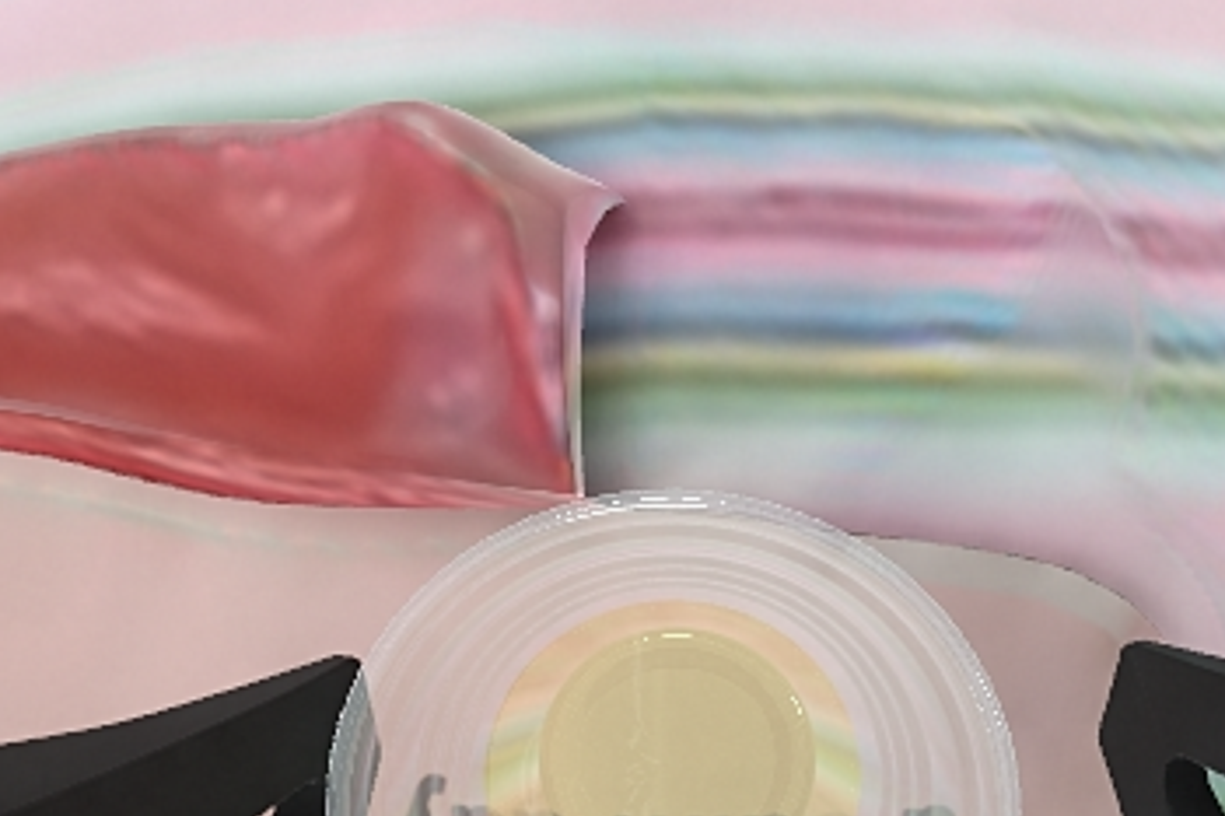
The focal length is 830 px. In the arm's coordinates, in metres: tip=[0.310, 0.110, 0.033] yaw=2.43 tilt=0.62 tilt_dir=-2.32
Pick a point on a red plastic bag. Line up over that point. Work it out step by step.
Red plastic bag: pixel (435, 320)
Going straight down, the gripper lands at: (729, 708)
Error right in the image ~ -0.047 m
Error up in the image ~ 0.060 m
Image right, in the arm's axes = (cos(yaw), sin(yaw)) = (cos(2.43), sin(2.43)) = (-0.757, 0.653)
Image up, in the arm's axes = (-sin(yaw), cos(yaw)) = (-0.653, -0.757)
Move = error right * image right + error up * image up = -0.047 * (-0.757, 0.653) + 0.060 * (-0.653, -0.757) = (-0.004, -0.076) m
New position = tip + move = (0.310, 0.110) + (-0.004, -0.076) = (0.306, 0.034) m
Distance to move = sqrt((-0.004)**2 + (-0.076)**2) = 0.076 m
Lined up already (within 0.02 m)? 0.076 >= 0.02, so no
